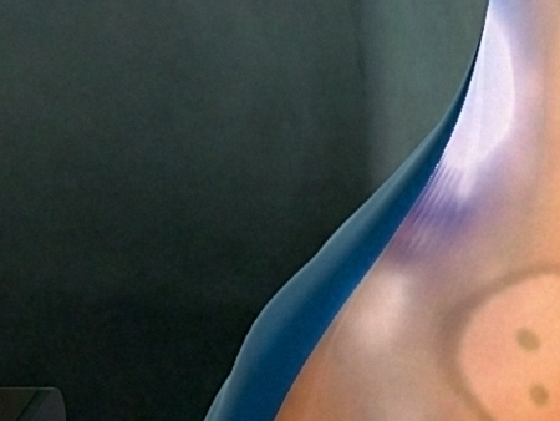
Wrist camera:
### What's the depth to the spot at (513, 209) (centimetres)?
approximately 12.2 centimetres

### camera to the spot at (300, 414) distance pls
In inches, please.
approximately 4.7 inches

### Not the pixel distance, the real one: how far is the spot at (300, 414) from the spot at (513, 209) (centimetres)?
approximately 2.8 centimetres

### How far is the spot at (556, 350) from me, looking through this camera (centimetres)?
approximately 13.2 centimetres

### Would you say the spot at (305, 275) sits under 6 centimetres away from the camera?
no

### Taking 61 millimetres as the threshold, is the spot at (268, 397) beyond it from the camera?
yes

